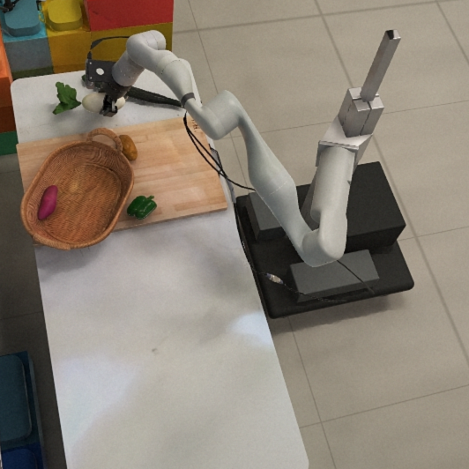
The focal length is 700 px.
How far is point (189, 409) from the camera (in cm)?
180.2
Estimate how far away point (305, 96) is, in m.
3.056
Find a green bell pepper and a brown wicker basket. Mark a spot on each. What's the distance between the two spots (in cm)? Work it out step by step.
Green bell pepper: pixel (135, 208), depth ≈ 197.7 cm
Brown wicker basket: pixel (71, 166), depth ≈ 208.1 cm
Gap across the image ≈ 24.2 cm
Depth gap = 208.1 - 197.7 = 10.4 cm
Straight-line distance = sqrt(gap across the image^2 + depth gap^2) = sqrt(24.2^2 + 10.4^2) = 26.3 cm
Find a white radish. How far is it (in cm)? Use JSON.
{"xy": [97, 101], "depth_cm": 213.5}
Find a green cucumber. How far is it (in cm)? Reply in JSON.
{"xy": [137, 95], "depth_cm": 222.5}
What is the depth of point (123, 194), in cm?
205.0
